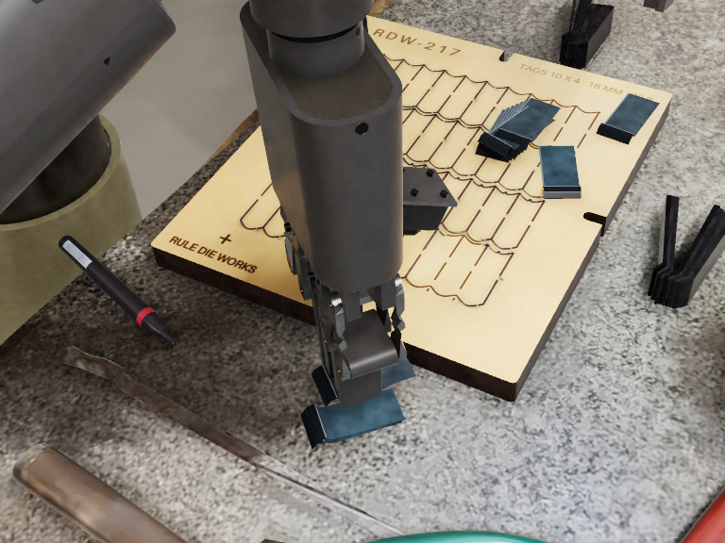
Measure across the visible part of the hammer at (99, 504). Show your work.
Physical size: about 2.5 cm
Edge pixels: (83, 528), (112, 487)
Size in pixels = sqrt((112 - 83)^2 + (528 - 487)^2) = 50 px
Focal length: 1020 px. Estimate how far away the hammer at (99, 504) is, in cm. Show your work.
Distance from the camera = focal length * physical size / size in pixels = 1020 * 2.5 / 50 = 51.0 cm
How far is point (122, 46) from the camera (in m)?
0.265
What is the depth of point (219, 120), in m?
2.377
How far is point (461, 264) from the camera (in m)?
0.623
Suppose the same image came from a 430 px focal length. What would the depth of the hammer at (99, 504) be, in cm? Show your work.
Distance from the camera = focal length * physical size / size in pixels = 430 * 2.5 / 50 = 21.5 cm
